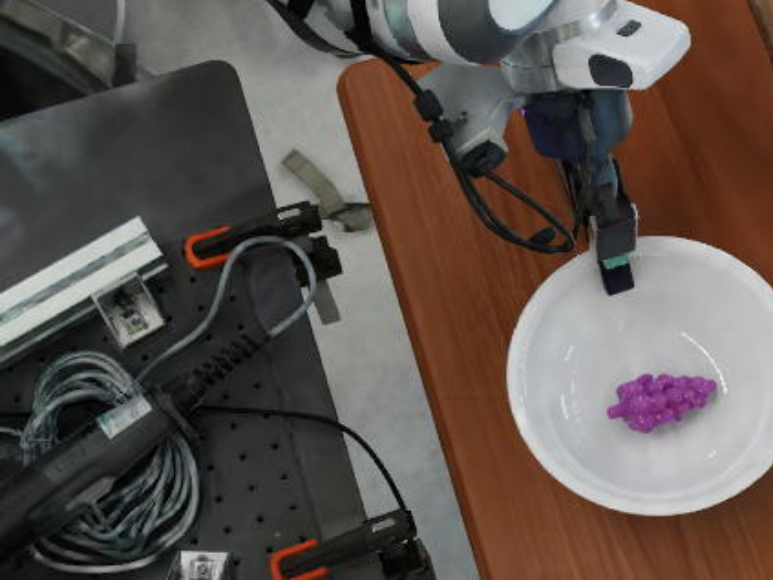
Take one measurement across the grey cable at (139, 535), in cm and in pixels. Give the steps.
Actual span ≈ 5.9 cm
Endpoints: (108, 497), (157, 557)
Span in pixels = √((157 − 108)² + (557 − 497)²) = 77 px
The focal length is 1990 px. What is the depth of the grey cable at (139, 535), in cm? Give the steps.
Depth = focal length × actual span / span in pixels = 1990 × 5.9 / 77 = 152.5 cm
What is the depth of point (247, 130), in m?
1.628
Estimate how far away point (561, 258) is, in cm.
153.2
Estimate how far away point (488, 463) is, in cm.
146.2
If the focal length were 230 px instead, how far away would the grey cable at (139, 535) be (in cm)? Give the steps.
Depth = focal length × actual span / span in pixels = 230 × 5.9 / 77 = 17.6 cm
